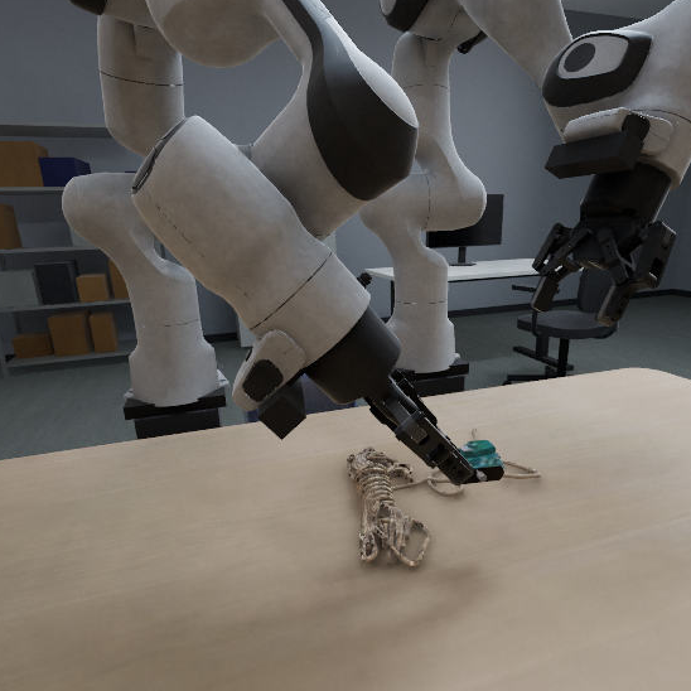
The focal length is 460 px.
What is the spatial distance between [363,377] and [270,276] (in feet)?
0.328

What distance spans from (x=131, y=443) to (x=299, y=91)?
581mm

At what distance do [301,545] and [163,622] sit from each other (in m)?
0.140

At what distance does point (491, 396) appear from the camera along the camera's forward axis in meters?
0.837

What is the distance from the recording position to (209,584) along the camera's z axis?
42.1 centimetres

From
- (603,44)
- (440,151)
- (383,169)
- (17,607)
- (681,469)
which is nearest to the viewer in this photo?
(383,169)

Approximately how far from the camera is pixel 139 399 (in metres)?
0.831

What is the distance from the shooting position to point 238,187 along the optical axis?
0.302m

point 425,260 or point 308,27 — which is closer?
point 308,27

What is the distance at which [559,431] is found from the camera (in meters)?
0.688

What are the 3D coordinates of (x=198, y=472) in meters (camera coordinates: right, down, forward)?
(-0.197, 0.171, 0.618)

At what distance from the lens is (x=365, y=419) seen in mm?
762

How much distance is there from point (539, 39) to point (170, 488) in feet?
2.555

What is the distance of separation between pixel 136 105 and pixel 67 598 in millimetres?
615

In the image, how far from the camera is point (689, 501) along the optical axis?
508mm

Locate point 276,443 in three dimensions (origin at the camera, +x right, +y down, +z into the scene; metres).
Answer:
(-0.103, 0.148, 0.691)

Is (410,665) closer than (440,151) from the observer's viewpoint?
Yes

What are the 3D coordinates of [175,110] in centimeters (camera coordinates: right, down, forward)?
(-24.9, -34.5, 69.3)

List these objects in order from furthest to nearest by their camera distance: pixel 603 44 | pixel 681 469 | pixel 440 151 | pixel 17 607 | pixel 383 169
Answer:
pixel 440 151
pixel 681 469
pixel 603 44
pixel 17 607
pixel 383 169

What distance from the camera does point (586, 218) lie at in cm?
51.0

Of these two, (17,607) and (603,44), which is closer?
(17,607)

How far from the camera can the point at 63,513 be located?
539 millimetres

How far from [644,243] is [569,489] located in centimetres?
29.0
